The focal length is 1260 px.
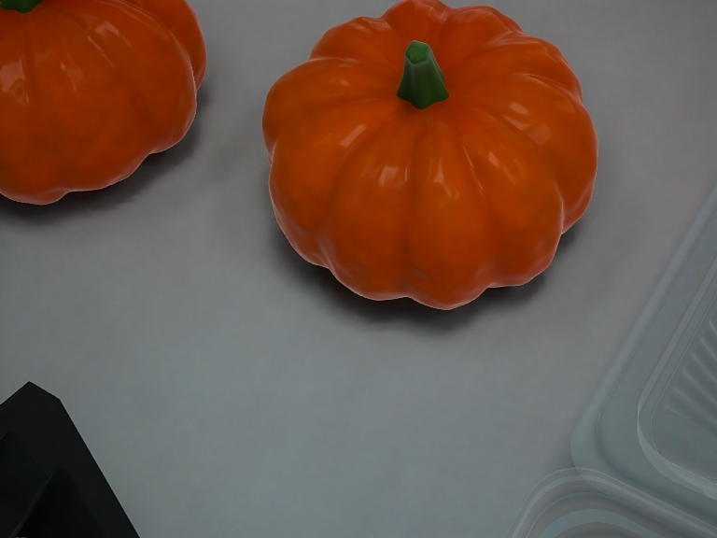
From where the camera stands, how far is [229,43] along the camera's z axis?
1.355ft

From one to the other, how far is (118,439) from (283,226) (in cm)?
7.1

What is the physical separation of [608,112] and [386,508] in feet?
0.47

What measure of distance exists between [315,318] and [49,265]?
0.08 metres

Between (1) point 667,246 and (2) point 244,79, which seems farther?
(2) point 244,79

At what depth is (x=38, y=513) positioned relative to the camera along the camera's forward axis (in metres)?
0.22

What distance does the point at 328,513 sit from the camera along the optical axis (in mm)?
313

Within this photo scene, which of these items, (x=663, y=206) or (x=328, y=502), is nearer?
(x=328, y=502)

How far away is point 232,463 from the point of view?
12.72 inches

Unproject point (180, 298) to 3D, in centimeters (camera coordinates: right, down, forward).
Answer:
(-5.0, 0.8, 35.5)

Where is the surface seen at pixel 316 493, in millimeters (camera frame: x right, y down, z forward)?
(-11, 56, 316)

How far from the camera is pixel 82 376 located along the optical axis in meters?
0.34

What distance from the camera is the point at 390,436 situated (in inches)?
12.73

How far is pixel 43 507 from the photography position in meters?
0.22

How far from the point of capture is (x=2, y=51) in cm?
33.9

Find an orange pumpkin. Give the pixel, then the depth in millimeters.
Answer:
[487,133], 308 millimeters

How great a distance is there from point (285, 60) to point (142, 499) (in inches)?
6.14

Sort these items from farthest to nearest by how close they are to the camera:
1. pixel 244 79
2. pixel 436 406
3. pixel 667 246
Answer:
pixel 244 79 > pixel 667 246 > pixel 436 406
